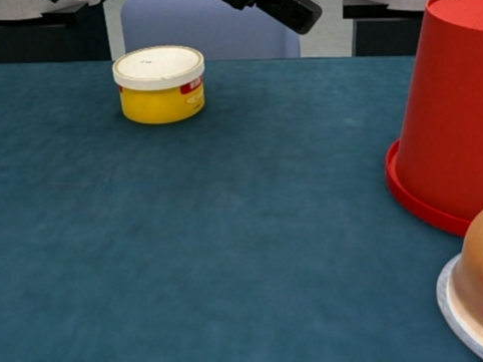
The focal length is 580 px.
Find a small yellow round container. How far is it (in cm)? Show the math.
Location: (161, 105)
Opposite edges: (122, 106), (203, 96)
Span in the image = √((203 - 122)² + (106 - 96)²) = 82 px
True span ≈ 6.7 cm
Distance from the camera = focal length × true span / span in the image = 580 × 6.7 / 82 = 47.4 cm
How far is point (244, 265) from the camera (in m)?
0.309
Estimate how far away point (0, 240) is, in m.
0.349
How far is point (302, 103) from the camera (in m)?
0.474
